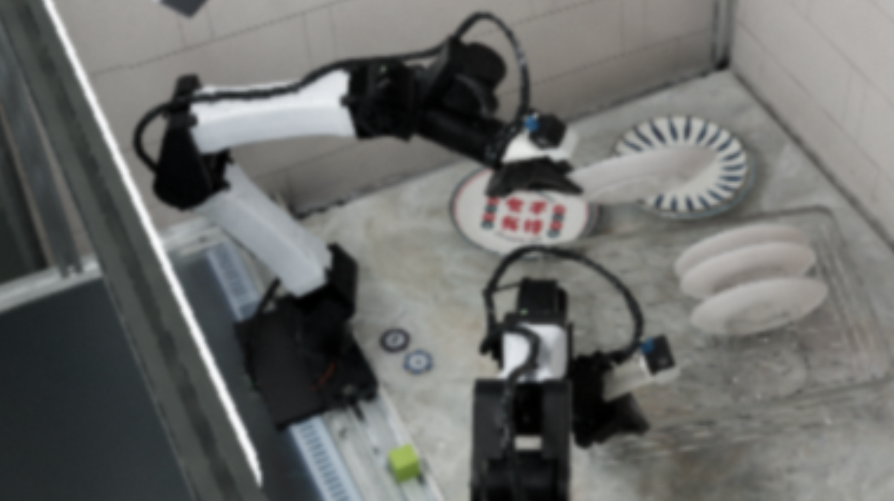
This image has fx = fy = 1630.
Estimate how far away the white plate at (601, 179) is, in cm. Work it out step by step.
True size ≈ 17.0 cm
Edges: (579, 187), (715, 160)
Size in pixels = √((715 - 579)² + (187 - 160)²) = 139 px
Depth = focal length · true size / size in pixels = 1630 · 17.0 / 139 = 199.4 cm
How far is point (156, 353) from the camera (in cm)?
90.1
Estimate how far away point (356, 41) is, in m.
2.264
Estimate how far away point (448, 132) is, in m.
1.850
